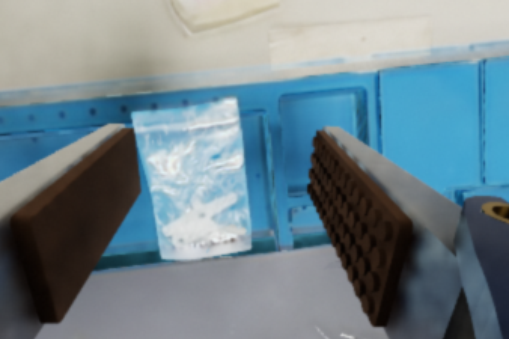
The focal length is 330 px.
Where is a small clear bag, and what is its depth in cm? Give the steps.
Location: (198, 161)
Edges: (149, 187), (245, 174)
Size in the image = sqrt((245 - 149)**2 + (187 - 174)**2) = 97 px
Physical size ~ 4.0 cm
Depth = focal length * physical size / size in the image = 330 * 4.0 / 97 = 13.6 cm
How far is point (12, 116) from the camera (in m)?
0.131
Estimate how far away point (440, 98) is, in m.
0.132
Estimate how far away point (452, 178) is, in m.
0.135
